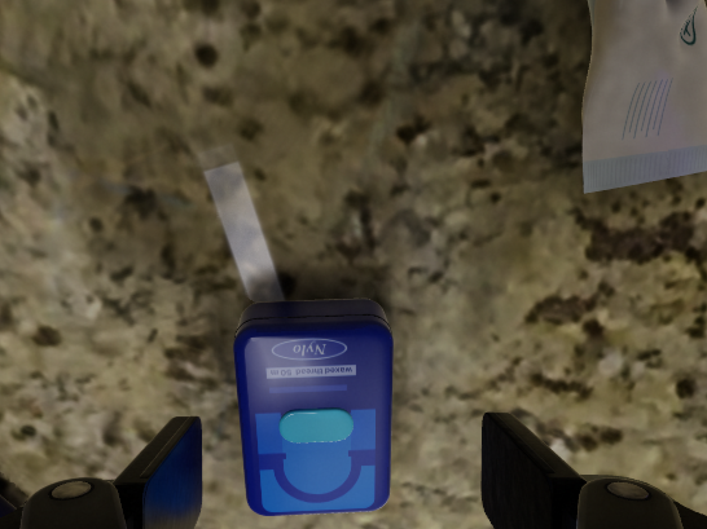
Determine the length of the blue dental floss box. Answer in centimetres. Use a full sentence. The real-world length of the blue dental floss box comes to approximately 5.7 cm.
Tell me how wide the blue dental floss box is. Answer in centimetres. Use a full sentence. The blue dental floss box measures 3.8 cm across.
